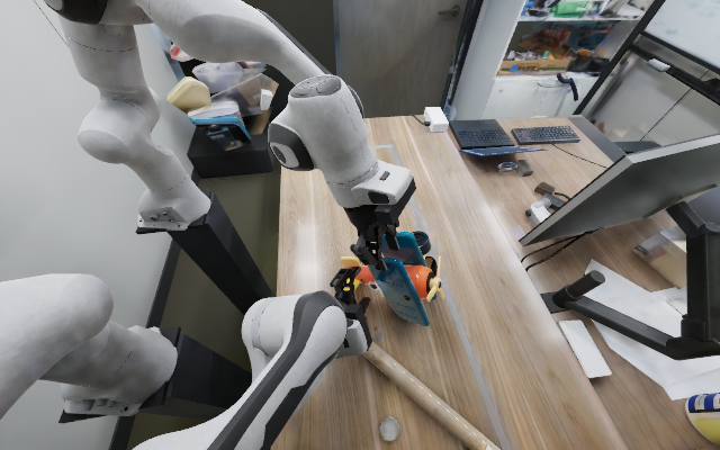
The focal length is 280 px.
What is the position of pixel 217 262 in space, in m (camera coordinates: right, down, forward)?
(-0.573, 0.152, 1.111)

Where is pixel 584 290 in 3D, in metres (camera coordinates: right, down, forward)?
(0.581, 0.170, 0.715)

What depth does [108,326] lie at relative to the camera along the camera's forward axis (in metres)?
0.505

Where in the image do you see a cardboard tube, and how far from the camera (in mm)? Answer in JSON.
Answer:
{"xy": [441, 414], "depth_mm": 580}

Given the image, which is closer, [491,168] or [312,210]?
[312,210]

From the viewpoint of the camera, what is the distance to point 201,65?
6.107 ft

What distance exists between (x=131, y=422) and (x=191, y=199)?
1.193 meters

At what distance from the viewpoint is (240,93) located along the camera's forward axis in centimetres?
190.0

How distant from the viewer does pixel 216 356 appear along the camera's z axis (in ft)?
2.853

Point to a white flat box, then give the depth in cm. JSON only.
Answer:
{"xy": [581, 339], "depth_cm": 71.4}

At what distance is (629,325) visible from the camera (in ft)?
2.305

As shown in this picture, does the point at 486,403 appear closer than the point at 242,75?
Yes

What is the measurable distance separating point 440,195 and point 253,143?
5.605 ft

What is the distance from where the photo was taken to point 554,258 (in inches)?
35.45

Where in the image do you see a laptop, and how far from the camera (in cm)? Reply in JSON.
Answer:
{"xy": [470, 136], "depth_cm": 126.4}

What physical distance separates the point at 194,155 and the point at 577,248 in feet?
7.801

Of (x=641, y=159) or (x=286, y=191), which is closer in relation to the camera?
(x=641, y=159)

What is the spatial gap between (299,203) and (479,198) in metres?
0.650

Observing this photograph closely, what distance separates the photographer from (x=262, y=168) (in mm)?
2277

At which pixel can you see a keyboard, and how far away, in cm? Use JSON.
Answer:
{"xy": [558, 135], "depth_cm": 127.6}

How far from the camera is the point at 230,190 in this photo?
86.83 inches

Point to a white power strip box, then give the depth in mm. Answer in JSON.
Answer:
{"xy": [441, 120], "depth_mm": 1221}
